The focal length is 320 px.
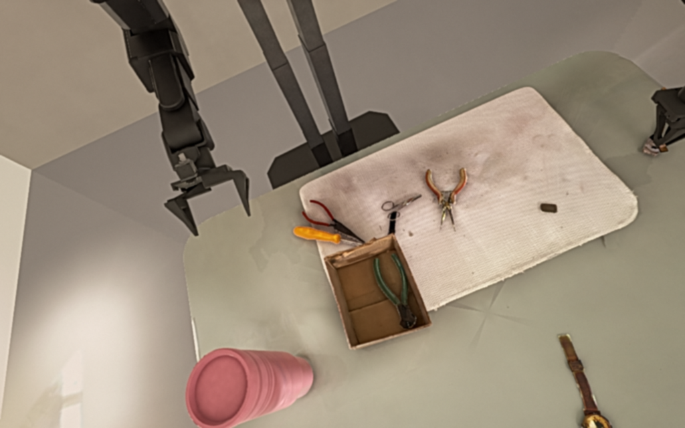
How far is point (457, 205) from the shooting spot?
65.8 cm

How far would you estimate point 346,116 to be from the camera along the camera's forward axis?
0.950 m

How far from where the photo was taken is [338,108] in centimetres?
91.1

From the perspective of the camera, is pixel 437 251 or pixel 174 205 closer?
pixel 174 205

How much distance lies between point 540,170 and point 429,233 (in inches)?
10.29

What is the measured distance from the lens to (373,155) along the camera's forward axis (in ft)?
2.464

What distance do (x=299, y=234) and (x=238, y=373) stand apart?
13.67 inches

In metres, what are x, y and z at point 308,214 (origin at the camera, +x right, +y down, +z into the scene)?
(-0.076, 0.001, 0.724)

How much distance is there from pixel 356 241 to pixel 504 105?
0.457m

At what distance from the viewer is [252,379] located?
14.08 inches

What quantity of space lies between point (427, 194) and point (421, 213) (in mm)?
47

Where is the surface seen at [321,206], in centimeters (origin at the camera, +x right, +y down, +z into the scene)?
(-4.7, -1.7, 71.2)

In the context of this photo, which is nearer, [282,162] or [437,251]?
[437,251]

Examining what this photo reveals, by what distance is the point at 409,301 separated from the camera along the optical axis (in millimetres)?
593

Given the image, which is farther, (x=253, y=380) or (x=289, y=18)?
(x=289, y=18)

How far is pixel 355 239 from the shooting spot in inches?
26.19

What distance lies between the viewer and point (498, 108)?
0.731 m
